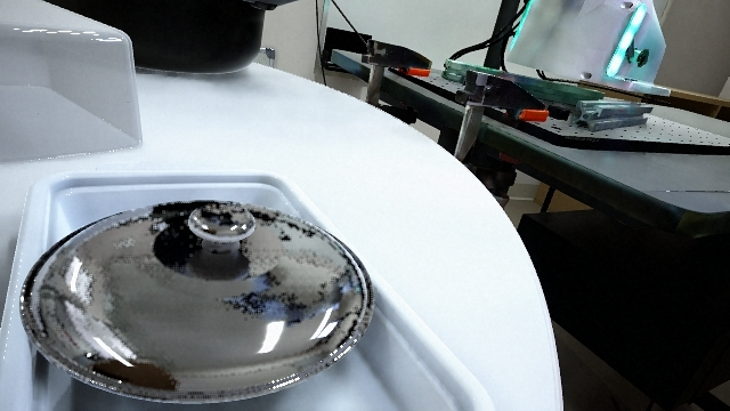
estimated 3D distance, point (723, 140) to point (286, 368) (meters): 0.741
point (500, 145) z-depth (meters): 0.409
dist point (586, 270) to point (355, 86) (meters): 1.353
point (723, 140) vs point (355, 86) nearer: point (723, 140)
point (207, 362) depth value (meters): 0.095
